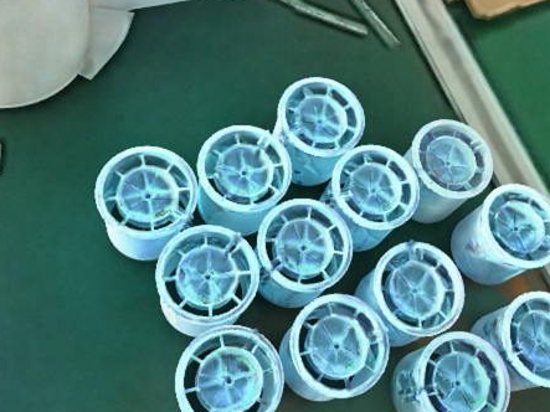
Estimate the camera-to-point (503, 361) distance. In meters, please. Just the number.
0.37
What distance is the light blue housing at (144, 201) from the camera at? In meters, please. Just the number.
0.38
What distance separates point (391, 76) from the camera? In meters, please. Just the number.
0.49
